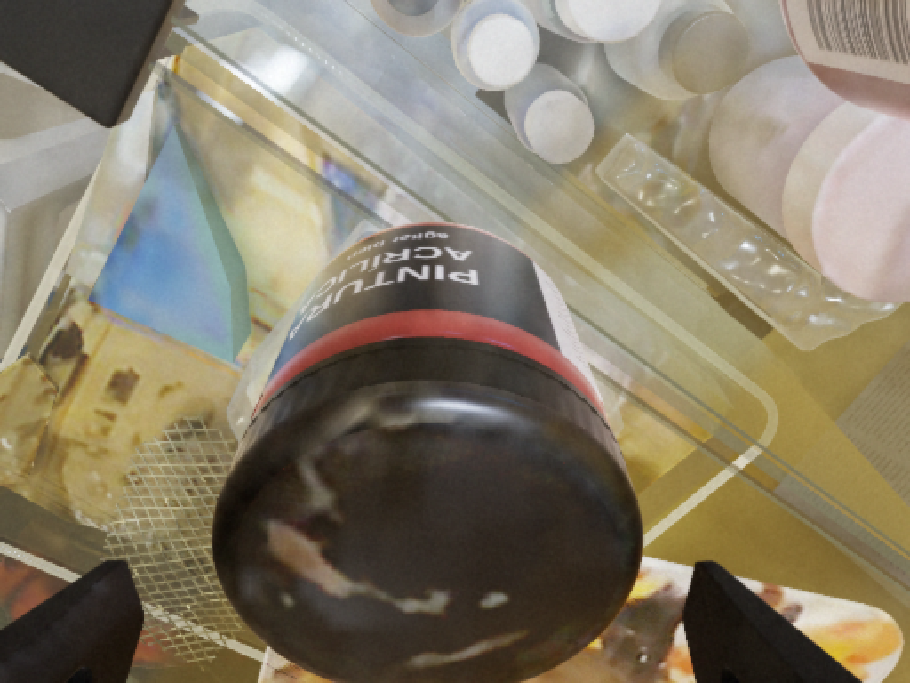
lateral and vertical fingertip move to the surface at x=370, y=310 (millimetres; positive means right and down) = (-7, -38)
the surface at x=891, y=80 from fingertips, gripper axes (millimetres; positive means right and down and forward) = (+77, -72, +38)
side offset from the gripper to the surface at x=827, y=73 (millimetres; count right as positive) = +78
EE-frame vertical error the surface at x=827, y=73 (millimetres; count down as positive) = -71
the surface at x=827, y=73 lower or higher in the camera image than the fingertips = higher
